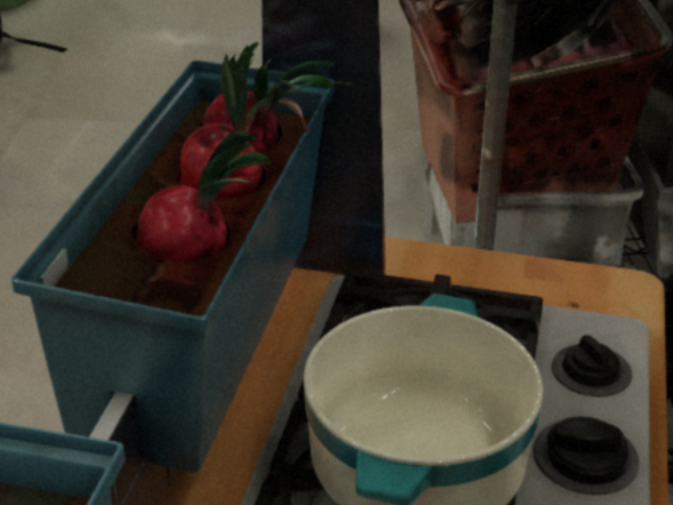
Is the distance from the camera to the radish at x=184, y=235 greater than the distance to the stove knob at x=605, y=372? (yes/no)
No.
Check if the spot at x=484, y=63 is closer to camera than the white pot at x=409, y=428. (yes/no)
No.
Camera distance of the spot at x=511, y=104?
Approximately 56.2 inches.
Hey, which is nearer the camera, the spot at x=36, y=339 or the spot at x=385, y=316?
The spot at x=385, y=316.
Need depth of the spot at x=248, y=56 from the camera.
Approximately 24.8 inches.
What's the range from the camera to the spot at x=244, y=397?
Approximately 28.2 inches.
Would the spot at x=193, y=489 be more than 20 inches from the camera in this shot? (yes/no)
Yes.
